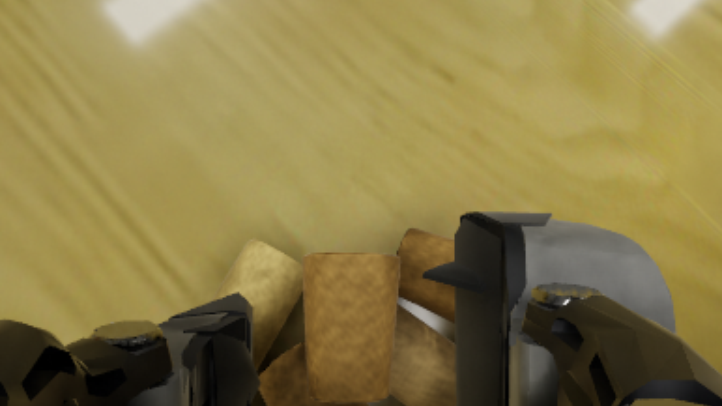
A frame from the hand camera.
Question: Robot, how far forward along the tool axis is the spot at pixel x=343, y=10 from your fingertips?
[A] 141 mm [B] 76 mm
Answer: B

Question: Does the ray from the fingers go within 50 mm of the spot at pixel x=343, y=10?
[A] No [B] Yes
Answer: A

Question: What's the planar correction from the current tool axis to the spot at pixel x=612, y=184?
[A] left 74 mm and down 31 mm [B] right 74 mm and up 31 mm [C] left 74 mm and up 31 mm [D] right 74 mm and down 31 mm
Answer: B

